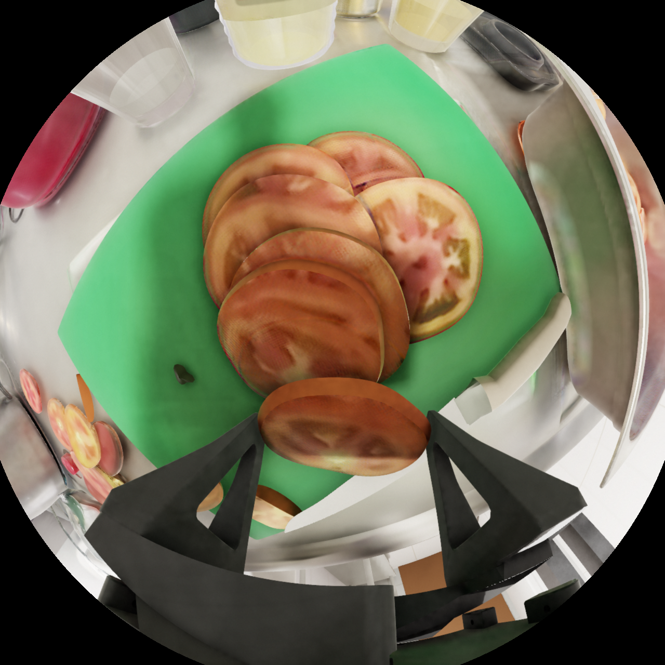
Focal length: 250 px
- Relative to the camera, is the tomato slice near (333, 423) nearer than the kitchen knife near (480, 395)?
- yes
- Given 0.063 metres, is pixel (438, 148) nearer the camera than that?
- no
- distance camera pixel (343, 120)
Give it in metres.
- It's 0.096 metres away.
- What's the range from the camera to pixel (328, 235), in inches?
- Depth: 3.1 inches.
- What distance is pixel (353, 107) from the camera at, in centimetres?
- It's roughly 9.4 centimetres from the lens.
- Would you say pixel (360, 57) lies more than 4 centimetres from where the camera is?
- yes
